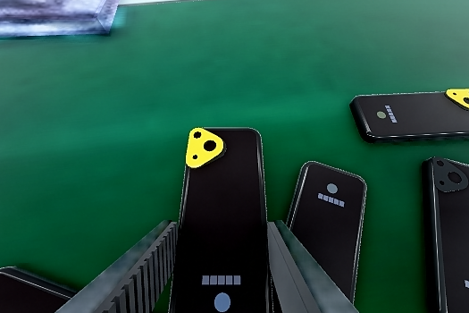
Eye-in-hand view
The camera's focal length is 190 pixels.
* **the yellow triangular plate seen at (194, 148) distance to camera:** 115 mm
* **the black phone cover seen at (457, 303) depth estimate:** 108 mm
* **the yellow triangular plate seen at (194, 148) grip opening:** 21 mm
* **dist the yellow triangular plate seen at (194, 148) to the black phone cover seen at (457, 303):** 177 mm
